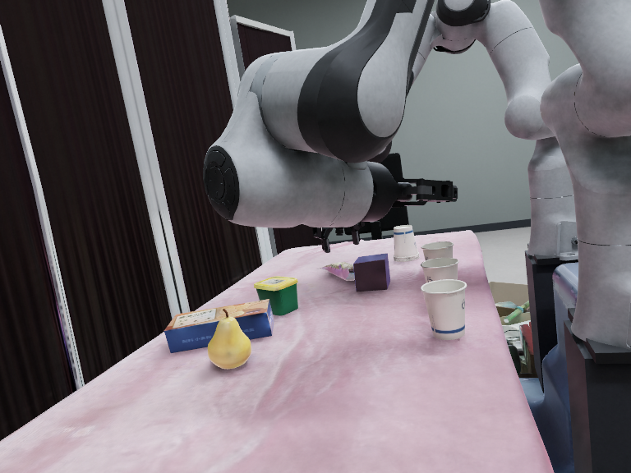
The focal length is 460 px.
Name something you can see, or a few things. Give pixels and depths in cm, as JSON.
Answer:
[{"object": "green tub", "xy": [279, 304], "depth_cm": 99.1}, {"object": "yellow pear", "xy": [235, 344], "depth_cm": 75.9}, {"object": "snack packet", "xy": [342, 270], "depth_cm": 118.9}, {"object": "white paper cup", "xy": [449, 296], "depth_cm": 72.5}, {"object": "purple block", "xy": [375, 270], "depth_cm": 106.3}]

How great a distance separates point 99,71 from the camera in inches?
50.58

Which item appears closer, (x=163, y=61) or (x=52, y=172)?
(x=52, y=172)

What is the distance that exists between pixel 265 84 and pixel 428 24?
86.8 centimetres

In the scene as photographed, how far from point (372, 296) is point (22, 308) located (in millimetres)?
747

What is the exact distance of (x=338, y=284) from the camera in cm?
117.8

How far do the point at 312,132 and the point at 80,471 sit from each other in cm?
48.9

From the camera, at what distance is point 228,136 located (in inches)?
16.97

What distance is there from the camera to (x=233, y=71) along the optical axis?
1865 mm

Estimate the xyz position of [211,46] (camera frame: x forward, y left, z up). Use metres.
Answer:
(1.782, 0.403, 0.737)

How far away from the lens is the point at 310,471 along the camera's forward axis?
1.585 feet

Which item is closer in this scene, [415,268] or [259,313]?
[259,313]

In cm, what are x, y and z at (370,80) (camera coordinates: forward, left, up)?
(36.6, -4.3, 12.4)

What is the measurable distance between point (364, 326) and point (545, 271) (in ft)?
1.672

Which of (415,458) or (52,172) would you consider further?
(52,172)

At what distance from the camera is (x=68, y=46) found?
1.200m

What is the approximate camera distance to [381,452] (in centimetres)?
49.6

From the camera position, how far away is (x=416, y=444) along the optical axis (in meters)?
0.499
